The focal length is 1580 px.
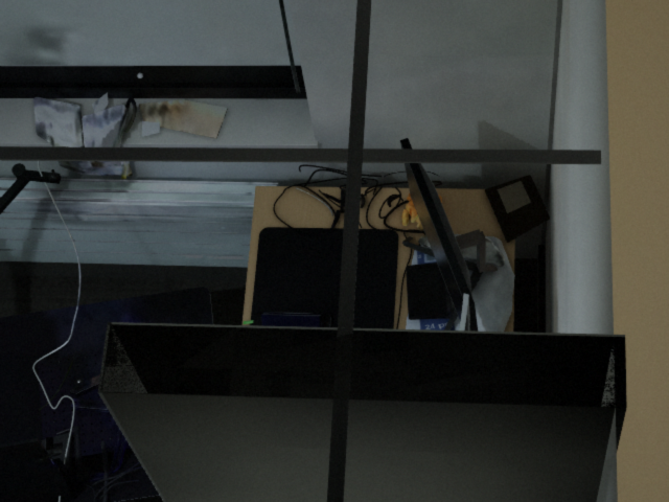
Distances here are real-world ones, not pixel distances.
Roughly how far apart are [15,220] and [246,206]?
76.2cm

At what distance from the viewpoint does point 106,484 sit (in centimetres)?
425.3

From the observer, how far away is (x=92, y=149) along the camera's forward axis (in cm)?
231.1

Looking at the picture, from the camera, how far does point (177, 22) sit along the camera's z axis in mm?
4341

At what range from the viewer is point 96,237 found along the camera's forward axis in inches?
198.49

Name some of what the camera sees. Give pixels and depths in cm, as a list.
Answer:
- monitor (424, 203): 409.0 cm
- flat tan rectangle (178, 117): 472.8 cm
- pale squarish packet (48, 118): 475.3 cm
- pale crumpled packet (98, 133): 468.6 cm

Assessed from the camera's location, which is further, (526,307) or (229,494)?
(526,307)

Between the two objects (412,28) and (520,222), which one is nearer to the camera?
(412,28)

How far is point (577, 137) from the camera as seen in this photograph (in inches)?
123.66

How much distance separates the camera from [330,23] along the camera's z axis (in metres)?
4.113

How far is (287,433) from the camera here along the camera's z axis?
7.340 ft

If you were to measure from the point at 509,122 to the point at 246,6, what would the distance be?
32.84 inches

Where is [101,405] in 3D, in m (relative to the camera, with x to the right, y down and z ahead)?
(-0.643, 0.426, 4.358)

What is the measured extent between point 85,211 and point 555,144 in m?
1.492

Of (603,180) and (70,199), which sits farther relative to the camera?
(70,199)

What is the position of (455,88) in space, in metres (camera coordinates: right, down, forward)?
(0.334, -0.450, 4.360)

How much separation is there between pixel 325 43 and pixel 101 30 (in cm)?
66.0

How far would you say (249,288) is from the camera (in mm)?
4484
